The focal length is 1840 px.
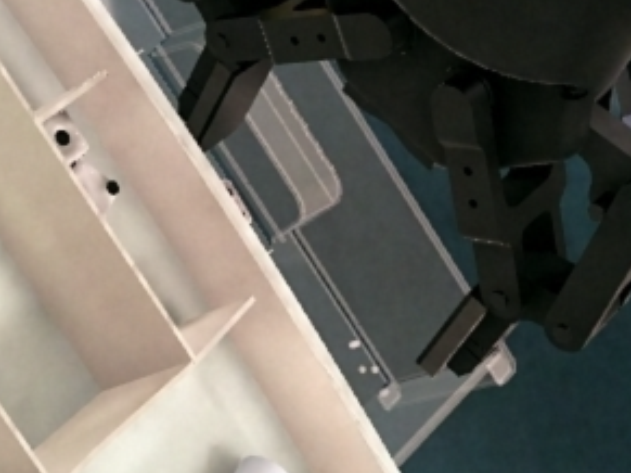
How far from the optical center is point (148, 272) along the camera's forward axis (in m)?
0.48

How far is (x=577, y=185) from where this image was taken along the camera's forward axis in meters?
0.89

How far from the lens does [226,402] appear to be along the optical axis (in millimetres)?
485

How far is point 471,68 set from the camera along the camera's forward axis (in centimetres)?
44.3

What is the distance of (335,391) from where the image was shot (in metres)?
0.47

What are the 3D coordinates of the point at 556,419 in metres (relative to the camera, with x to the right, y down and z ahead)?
(0.110, 0.084, 0.841)

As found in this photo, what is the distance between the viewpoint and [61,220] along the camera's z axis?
1.423 feet

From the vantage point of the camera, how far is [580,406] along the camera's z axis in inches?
33.58

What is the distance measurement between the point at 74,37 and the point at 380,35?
79 millimetres

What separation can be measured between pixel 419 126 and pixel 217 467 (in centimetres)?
10.3

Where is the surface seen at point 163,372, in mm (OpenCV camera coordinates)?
(-36, 32, 439)

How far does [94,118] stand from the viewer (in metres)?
0.48

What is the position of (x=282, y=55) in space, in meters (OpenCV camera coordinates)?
(-0.008, -0.046, 0.470)

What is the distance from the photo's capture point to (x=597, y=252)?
1.460ft
